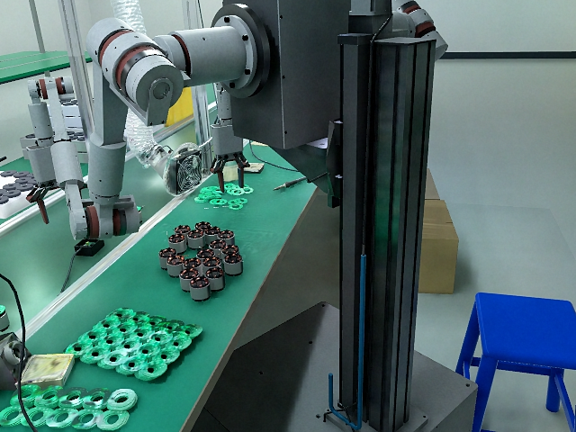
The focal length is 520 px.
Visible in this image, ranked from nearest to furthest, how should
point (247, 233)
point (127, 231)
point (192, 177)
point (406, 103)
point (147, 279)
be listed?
point (406, 103), point (127, 231), point (147, 279), point (247, 233), point (192, 177)

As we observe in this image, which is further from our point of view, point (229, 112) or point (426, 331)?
point (426, 331)

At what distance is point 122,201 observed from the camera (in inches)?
45.27

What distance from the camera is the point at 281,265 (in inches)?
109.52

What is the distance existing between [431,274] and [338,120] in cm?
163.4

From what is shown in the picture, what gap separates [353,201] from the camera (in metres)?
0.999

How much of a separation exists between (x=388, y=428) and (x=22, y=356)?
2.531 feet

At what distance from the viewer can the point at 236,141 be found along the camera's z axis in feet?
4.943

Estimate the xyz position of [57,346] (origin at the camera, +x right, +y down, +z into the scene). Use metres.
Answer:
(-0.447, 0.252, 1.017)

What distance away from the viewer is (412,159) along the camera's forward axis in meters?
0.942

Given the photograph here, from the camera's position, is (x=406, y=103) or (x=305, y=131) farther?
(x=305, y=131)

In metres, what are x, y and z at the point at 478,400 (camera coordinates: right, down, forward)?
(0.524, 0.509, 1.446)

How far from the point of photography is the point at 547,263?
270.8 cm

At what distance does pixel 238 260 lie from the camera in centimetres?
122.5

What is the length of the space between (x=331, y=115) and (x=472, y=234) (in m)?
2.228

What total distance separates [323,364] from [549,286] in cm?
156.4

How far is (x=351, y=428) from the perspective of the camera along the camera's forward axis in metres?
1.215
